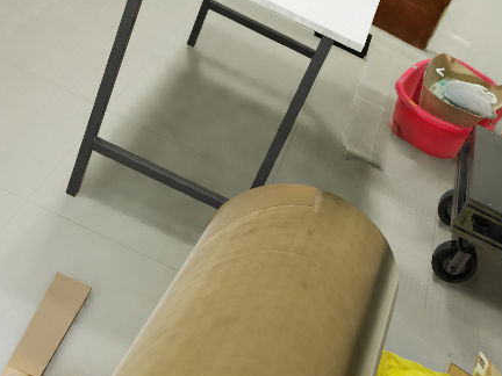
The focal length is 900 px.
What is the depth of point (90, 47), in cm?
321.9
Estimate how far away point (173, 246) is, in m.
2.567
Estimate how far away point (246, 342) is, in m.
1.631
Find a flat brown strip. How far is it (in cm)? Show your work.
Position in the image: (65, 311)
Edge pixels: (12, 354), (45, 370)
Size in the image = √((45 - 12)² + (370 - 354)²) = 37 px
Real size ≈ 8.1 cm
Depth = focal length × real size / size in the image = 900 × 8.1 / 37 = 197.0 cm
